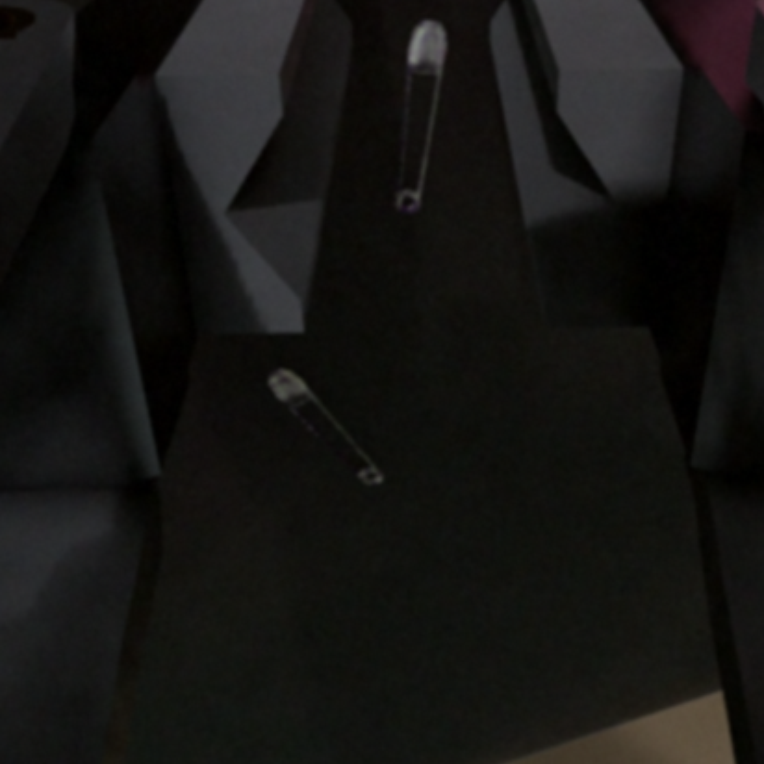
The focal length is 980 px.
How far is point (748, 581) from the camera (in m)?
0.05
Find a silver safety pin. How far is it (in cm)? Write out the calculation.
Location: (421, 45)
Edge pixels: (413, 211), (429, 20)
Size in the image = √((429 - 413)² + (211 - 20)²) = 192 px
Physical size ≈ 2.9 cm
Distance from the camera = focal length × physical size / size in the image = 980 × 2.9 / 192 = 14.8 cm
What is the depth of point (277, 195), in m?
0.07
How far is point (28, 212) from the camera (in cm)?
3.9
